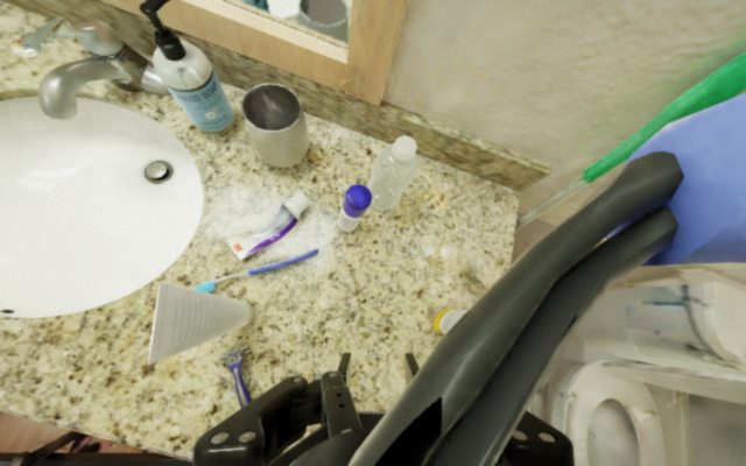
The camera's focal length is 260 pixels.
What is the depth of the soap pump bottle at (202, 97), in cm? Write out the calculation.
Physical span ≈ 12.1 cm
Endpoints: (178, 60), (226, 132)
Span in pixels = sqrt((226 - 178)^2 + (132 - 60)^2) = 87 px
Distance = focal length * physical span / span in pixels = 260 * 12.1 / 87 = 36.2 cm
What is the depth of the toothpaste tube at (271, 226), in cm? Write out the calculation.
Physical span ≈ 11.3 cm
Endpoints: (234, 251), (297, 209)
Span in pixels = sqrt((297 - 234)^2 + (251 - 209)^2) = 76 px
Distance = focal length * physical span / span in pixels = 260 * 11.3 / 76 = 38.7 cm
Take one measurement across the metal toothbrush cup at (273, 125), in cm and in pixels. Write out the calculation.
Physical span ≈ 8.0 cm
Endpoints: (249, 134), (304, 115)
Span in pixels = sqrt((304 - 249)^2 + (134 - 115)^2) = 58 px
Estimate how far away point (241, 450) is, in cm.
9.1
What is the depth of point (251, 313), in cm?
37.6
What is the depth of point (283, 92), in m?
0.380
